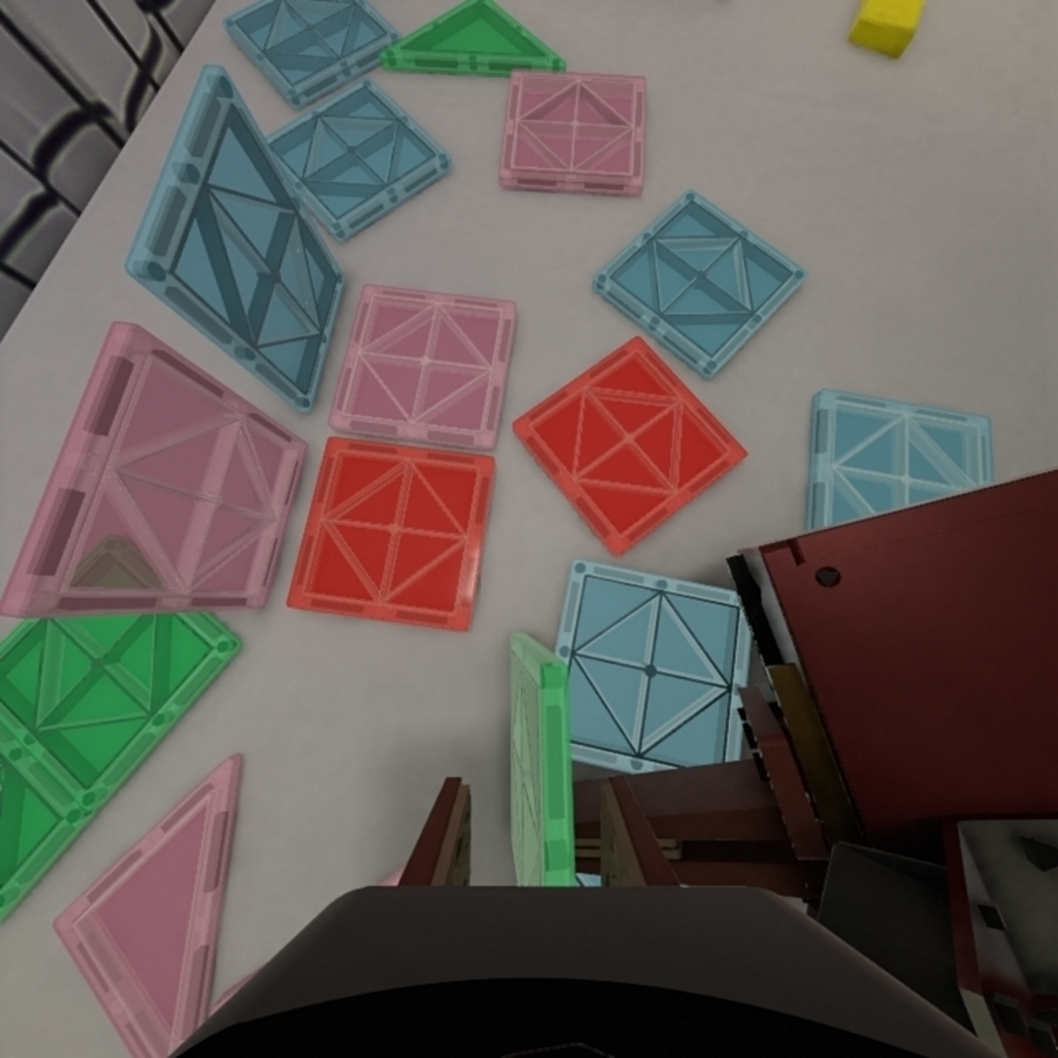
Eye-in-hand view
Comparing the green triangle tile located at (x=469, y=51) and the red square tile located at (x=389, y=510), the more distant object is the green triangle tile.
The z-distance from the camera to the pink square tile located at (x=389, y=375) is 16.5 cm.
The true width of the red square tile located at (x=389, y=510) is 7.5 cm.
